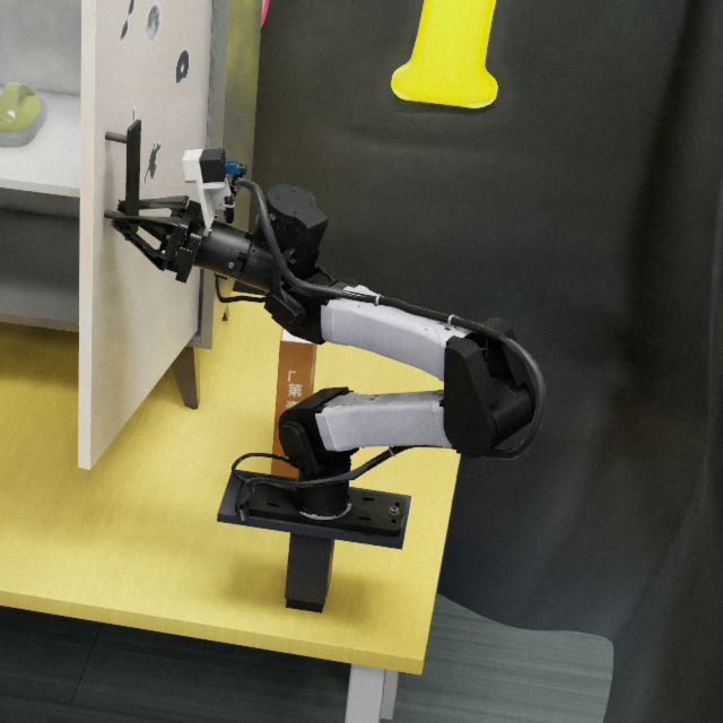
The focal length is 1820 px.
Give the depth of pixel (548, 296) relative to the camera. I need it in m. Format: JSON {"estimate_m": 3.13}
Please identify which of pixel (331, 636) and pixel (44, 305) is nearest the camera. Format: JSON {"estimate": "pixel (331, 636)"}
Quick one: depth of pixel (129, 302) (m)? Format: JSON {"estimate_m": 2.23}
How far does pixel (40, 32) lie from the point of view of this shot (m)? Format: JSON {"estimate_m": 2.64}
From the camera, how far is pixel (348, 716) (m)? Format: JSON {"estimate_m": 2.35}
